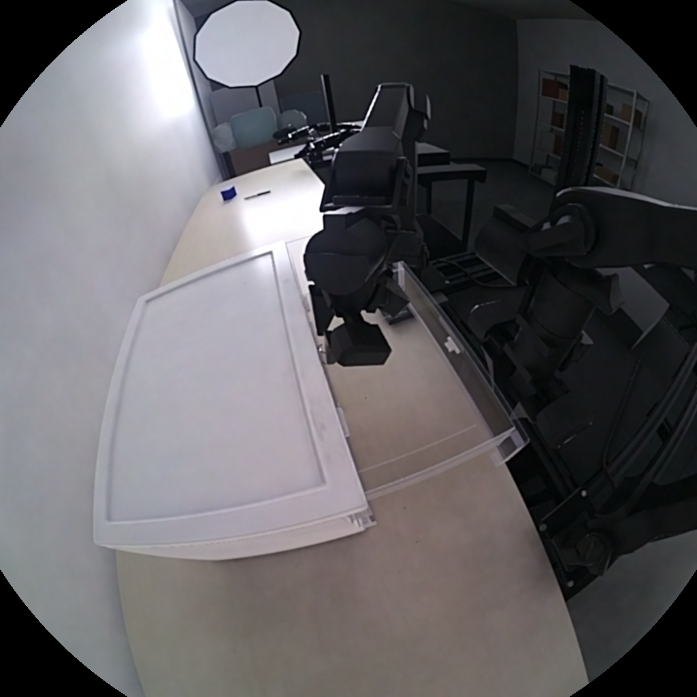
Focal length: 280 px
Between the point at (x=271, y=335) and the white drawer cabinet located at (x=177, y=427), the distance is 12.2cm.
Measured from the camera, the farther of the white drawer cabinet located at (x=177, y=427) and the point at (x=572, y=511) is the point at (x=572, y=511).
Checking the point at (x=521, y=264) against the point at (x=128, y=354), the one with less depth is the point at (x=521, y=264).
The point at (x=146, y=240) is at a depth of 76.3cm.
